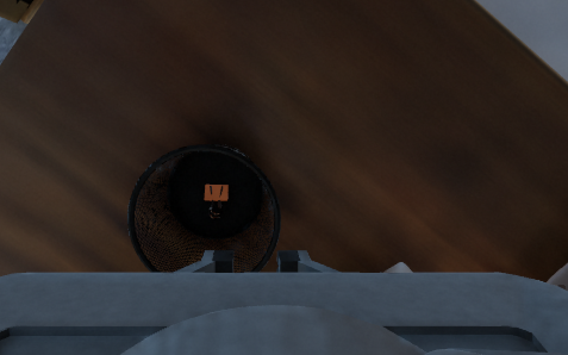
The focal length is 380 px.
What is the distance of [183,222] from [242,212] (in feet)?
0.165

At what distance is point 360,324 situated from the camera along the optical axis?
0.065 m

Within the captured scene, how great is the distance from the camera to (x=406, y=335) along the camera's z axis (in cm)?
11.0

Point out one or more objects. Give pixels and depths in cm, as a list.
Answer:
- orange binder clip [220, 194]: 31.0 cm
- black mesh pen holder [198, 157]: 31.1 cm

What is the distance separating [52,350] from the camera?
0.307 feet

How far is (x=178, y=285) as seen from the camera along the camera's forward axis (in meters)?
0.127

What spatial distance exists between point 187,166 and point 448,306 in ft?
0.771

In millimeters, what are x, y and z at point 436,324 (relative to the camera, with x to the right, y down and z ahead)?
(42, 41, 112)

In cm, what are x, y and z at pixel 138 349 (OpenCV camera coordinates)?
(-2.4, 2.8, 6.1)

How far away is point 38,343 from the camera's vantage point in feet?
0.315

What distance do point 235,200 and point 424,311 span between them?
0.718 ft

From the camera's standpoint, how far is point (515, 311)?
0.121 meters

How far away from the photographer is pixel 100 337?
0.329 feet

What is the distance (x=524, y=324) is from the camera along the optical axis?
114 millimetres

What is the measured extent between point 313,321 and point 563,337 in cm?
8.2

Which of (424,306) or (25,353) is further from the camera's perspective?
(424,306)

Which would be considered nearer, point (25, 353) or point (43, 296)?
point (25, 353)

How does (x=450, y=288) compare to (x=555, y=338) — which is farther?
(x=450, y=288)
